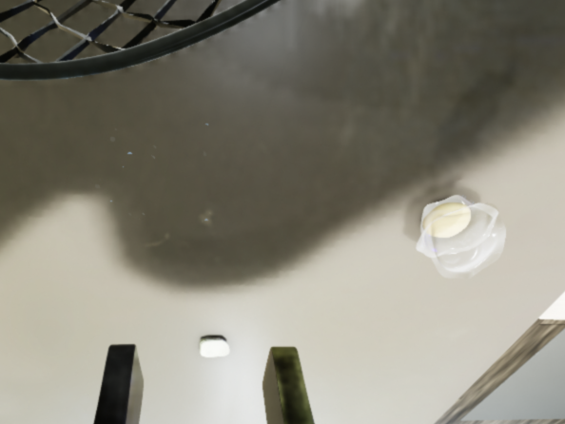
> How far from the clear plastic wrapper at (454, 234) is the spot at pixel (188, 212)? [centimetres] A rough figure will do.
About 14 centimetres
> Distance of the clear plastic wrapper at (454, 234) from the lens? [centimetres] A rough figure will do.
About 22 centimetres
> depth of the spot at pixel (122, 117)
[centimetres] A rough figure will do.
About 17 centimetres
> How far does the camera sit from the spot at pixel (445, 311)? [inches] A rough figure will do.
About 12 inches
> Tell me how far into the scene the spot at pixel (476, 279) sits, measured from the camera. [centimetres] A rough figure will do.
About 30 centimetres
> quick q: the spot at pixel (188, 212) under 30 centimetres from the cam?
Yes
